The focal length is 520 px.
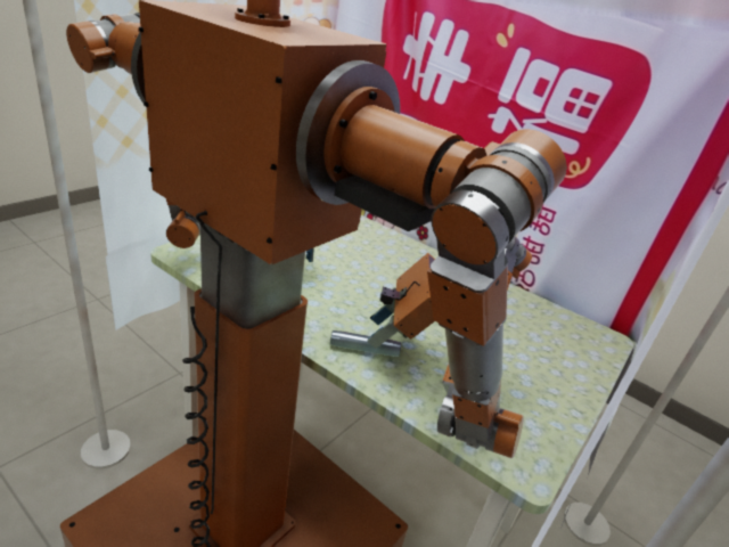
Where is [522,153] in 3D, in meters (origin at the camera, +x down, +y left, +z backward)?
(-0.116, -0.152, -0.500)

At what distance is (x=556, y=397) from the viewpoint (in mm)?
1009

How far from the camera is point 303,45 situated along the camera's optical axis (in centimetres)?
54.0

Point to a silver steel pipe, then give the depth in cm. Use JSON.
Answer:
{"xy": [362, 344], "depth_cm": 102.0}

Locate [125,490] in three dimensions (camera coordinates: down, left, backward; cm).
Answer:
(51.2, 56.3, -122.2)

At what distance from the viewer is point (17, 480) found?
58.30 inches

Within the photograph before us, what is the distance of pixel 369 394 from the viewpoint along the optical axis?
0.94 metres

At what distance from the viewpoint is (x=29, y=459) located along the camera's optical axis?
1.54 meters

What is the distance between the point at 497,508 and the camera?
0.91 meters

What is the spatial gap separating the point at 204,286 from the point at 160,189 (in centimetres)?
16.4

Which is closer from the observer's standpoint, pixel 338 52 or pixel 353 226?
pixel 338 52

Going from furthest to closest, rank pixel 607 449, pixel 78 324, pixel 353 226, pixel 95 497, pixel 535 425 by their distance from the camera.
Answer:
pixel 78 324, pixel 607 449, pixel 95 497, pixel 535 425, pixel 353 226

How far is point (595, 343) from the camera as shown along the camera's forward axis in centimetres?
118.2

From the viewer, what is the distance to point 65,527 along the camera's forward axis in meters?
1.13

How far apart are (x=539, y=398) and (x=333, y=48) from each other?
0.75 m

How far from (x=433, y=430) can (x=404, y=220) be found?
1.554ft

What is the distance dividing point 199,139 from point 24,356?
5.451 feet

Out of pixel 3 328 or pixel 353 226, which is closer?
pixel 353 226
